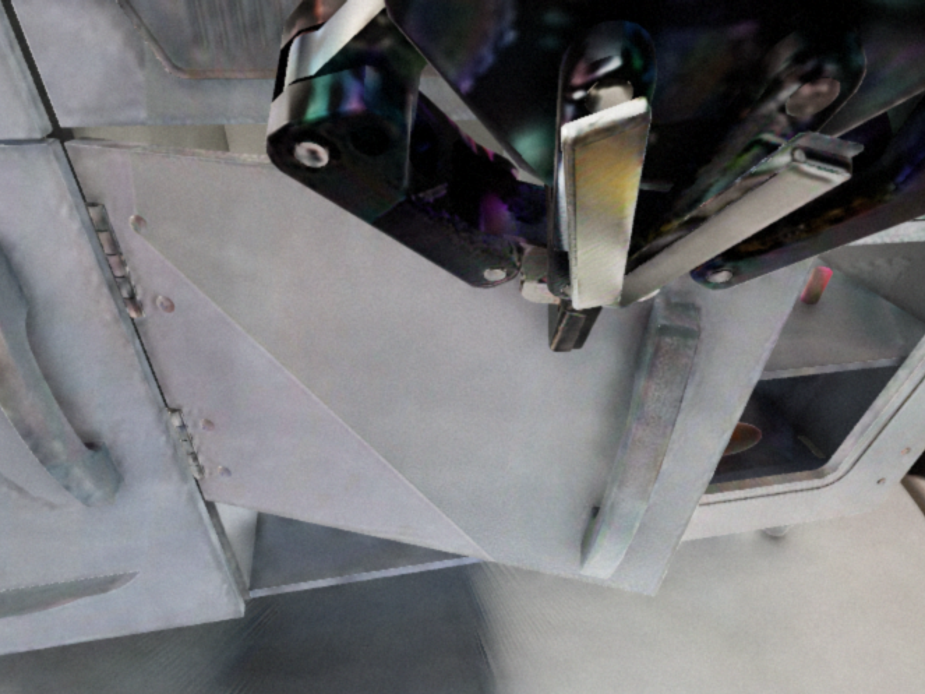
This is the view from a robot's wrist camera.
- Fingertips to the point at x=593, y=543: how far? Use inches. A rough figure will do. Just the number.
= 4
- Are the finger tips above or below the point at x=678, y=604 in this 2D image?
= above
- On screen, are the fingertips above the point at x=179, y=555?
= yes
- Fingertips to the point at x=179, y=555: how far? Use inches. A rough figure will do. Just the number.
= 10
